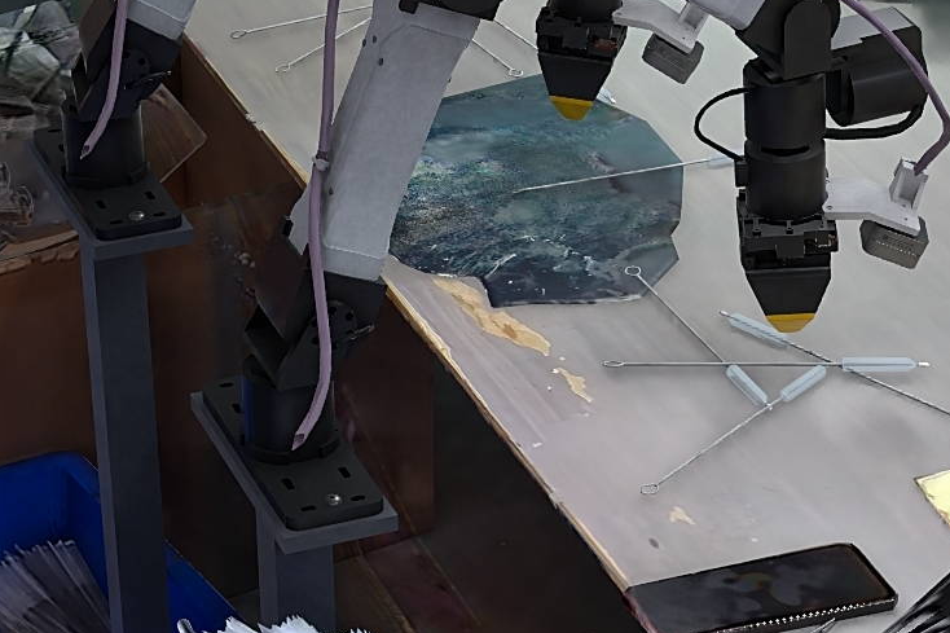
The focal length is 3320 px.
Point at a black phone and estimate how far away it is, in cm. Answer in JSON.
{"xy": [796, 603], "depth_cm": 213.1}
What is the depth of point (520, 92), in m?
2.830
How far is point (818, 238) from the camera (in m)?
2.310
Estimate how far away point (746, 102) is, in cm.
229.5
